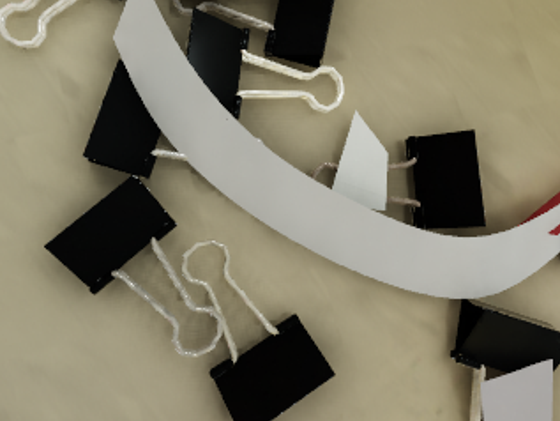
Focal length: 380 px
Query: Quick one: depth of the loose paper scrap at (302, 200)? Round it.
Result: 4 in
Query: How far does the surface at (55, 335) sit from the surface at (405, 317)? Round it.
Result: 3 in
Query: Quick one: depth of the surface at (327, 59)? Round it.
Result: 4 in
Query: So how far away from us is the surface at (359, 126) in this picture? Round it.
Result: 4 in
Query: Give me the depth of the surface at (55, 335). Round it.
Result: 4 in
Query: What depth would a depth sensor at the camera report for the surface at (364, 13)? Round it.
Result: 4 in
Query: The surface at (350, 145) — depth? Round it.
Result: 4 in
